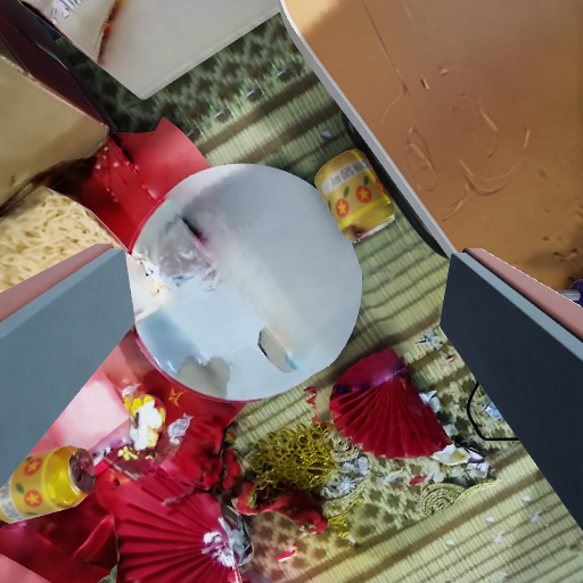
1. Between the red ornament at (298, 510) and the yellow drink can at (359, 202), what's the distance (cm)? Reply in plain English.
They're about 38.5 cm apart.
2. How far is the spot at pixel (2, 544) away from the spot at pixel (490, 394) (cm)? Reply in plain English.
Straight line: 63.9 cm.
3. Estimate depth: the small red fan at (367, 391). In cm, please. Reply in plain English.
Somewhere near 50.5 cm.
